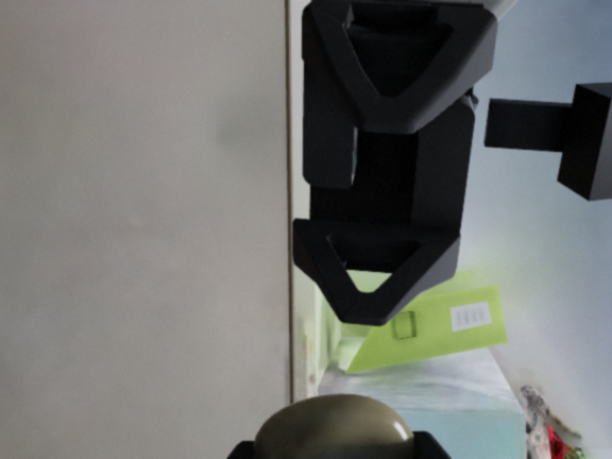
<question>As seen in the photo, which lies farther from the camera: point (415, 324) or point (140, 325)?
a. point (415, 324)
b. point (140, 325)</question>
<answer>a</answer>
<question>Guess how far point (273, 137) is from the lens.
a. 53.8 cm
b. 88.1 cm</question>
<answer>b</answer>
<question>what depth is point (114, 148) at
a. 90.8 cm
b. 18.8 cm
c. 41.3 cm
d. 8.6 cm</question>
<answer>a</answer>
<question>Along the viewing direction, how far away is point (209, 69)?
a. 88.7 cm
b. 186.3 cm
c. 391.4 cm</question>
<answer>a</answer>
<question>depth from camera for point (165, 383)
a. 91.4 cm
b. 166.0 cm
c. 301.4 cm
d. 547.2 cm</question>
<answer>a</answer>
<question>Give me the range from the camera to point (284, 77).
a. 87.5 cm
b. 151.8 cm</question>
<answer>a</answer>
